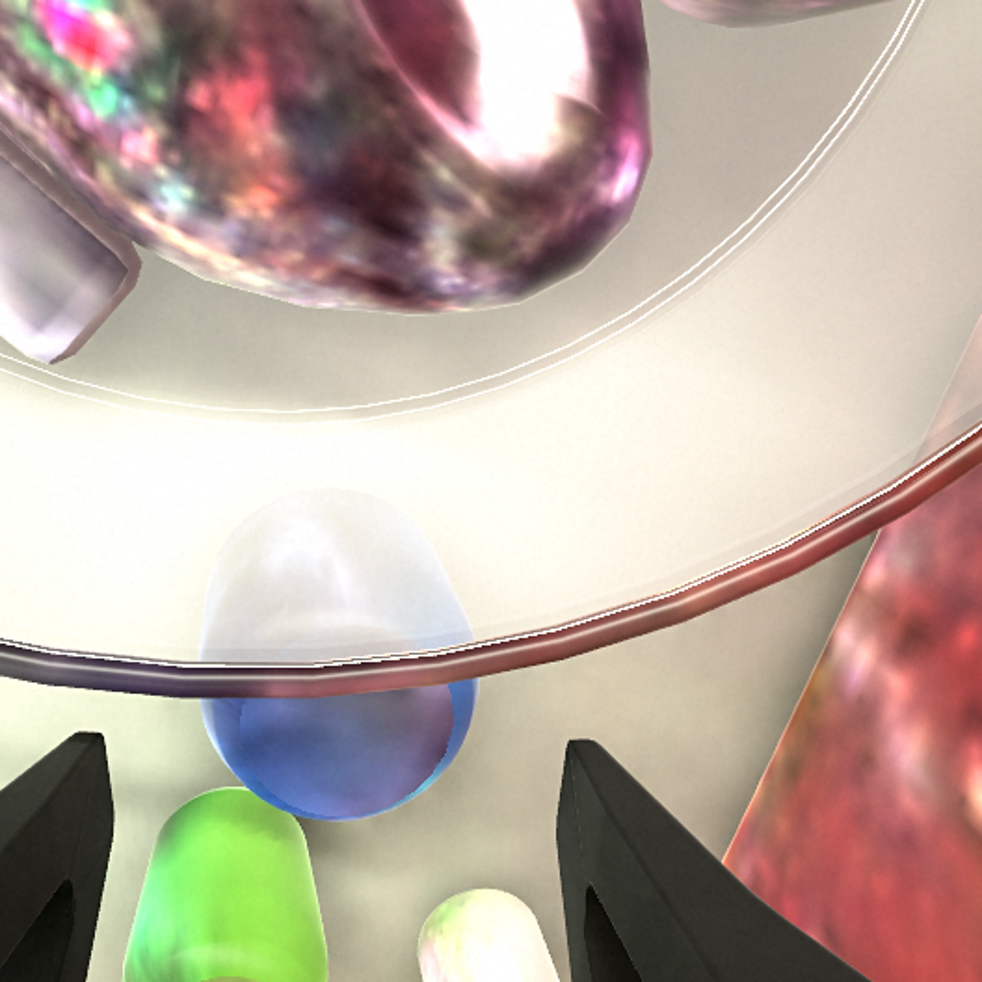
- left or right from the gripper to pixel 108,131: left
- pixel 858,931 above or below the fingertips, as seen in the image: below
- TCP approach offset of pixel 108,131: 14 mm
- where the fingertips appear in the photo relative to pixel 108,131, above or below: below
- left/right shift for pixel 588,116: 25 mm right
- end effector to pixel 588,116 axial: 20 mm
